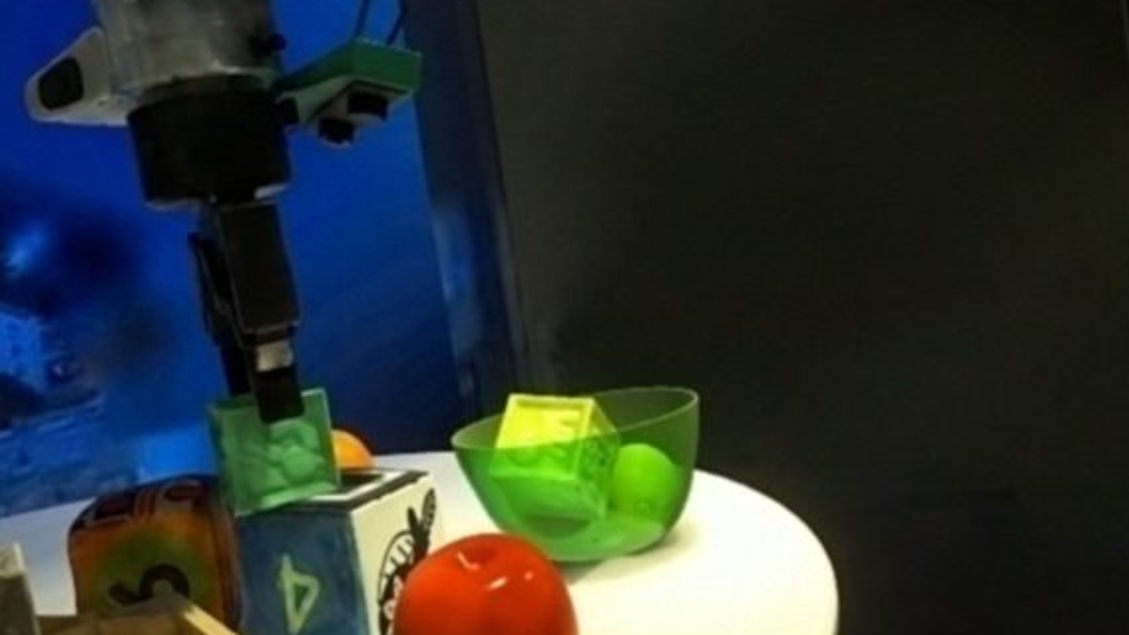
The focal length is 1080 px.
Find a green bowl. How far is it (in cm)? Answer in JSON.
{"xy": [652, 484], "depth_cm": 59.9}
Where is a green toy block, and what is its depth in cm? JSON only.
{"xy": [289, 450], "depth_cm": 53.9}
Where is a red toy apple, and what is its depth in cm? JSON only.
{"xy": [484, 598], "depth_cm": 40.9}
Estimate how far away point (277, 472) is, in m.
0.536
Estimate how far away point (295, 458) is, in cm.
53.8
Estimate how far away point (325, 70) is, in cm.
53.6
